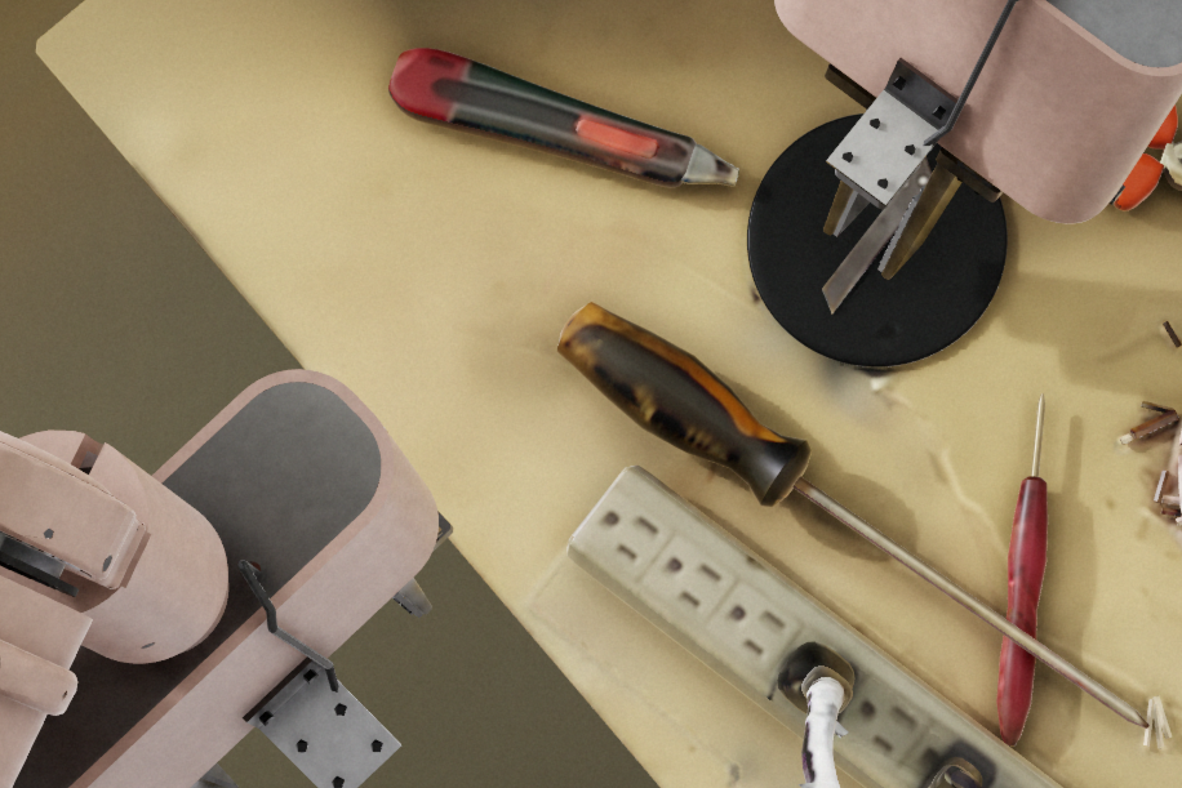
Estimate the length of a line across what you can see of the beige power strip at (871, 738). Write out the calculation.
Real size ≈ 4.8 cm
Opposite edges: (845, 773), (918, 677)
Size in the image = √((918 - 845)² + (773 - 677)²) = 121 px
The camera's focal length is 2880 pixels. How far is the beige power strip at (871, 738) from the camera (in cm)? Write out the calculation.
Distance = focal length · real size / size in the image = 2880 · 4.8 / 121 = 114.2 cm
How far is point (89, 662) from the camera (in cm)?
79.8
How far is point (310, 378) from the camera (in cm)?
81.1
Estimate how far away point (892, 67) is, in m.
1.039
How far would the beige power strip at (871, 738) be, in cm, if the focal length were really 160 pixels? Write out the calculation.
Distance = focal length · real size / size in the image = 160 · 4.8 / 121 = 6.3 cm
